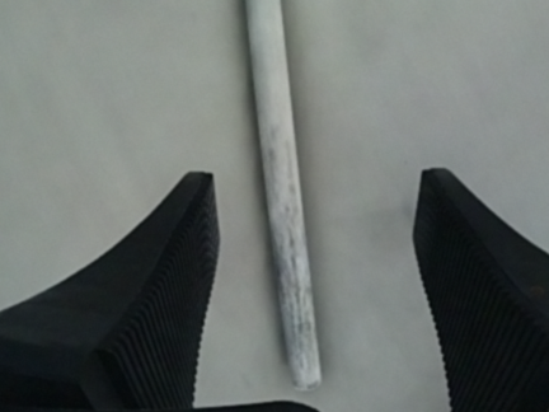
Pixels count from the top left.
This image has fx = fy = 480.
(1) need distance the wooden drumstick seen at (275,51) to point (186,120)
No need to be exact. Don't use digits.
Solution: Five centimetres
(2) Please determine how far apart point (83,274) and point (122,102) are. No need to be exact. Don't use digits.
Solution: Fourteen centimetres
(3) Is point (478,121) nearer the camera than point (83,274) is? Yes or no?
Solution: No
